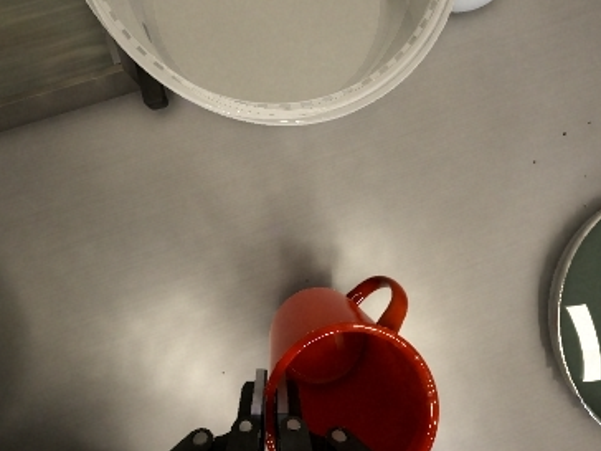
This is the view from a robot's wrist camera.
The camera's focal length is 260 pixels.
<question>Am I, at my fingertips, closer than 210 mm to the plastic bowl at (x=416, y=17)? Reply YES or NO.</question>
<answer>NO</answer>
